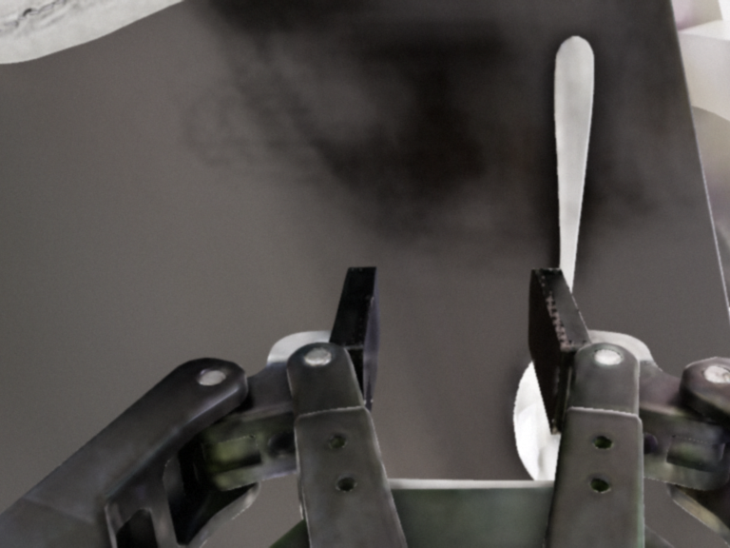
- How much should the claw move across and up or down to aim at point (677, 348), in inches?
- right 4in; down 3in
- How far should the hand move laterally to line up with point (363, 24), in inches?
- left 1in
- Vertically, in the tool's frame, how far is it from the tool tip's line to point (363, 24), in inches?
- up 2in
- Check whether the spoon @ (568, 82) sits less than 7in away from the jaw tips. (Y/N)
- Y
